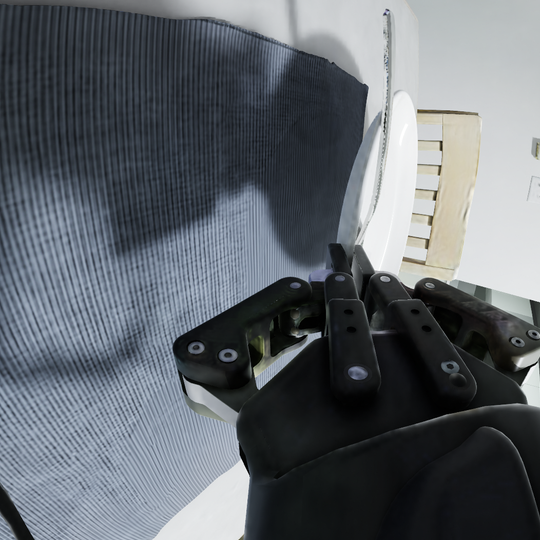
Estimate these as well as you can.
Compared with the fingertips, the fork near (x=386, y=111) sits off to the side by 0.019 metres right.
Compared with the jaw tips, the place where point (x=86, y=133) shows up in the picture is higher.
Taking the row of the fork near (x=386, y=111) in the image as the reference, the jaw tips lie below it.
